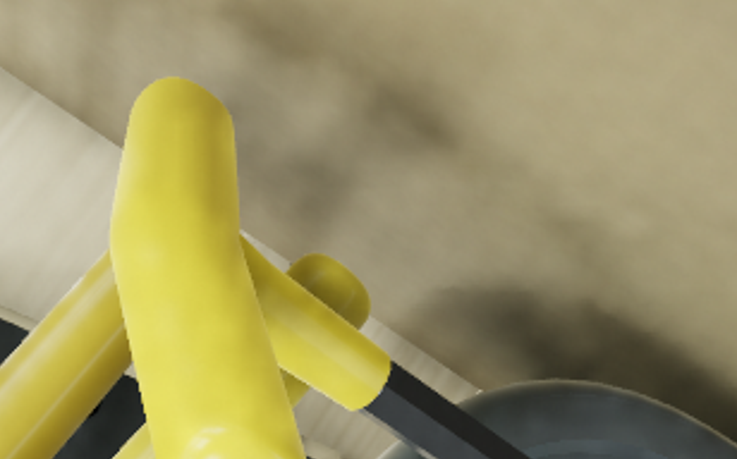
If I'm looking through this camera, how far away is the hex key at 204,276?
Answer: 25.0 cm
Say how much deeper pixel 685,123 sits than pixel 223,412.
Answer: 7.9 cm
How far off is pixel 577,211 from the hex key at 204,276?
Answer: 12.8 cm
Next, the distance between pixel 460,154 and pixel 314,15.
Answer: 4.4 cm
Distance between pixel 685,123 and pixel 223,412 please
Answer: 11.5 cm
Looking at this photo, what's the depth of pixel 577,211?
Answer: 35.8 cm
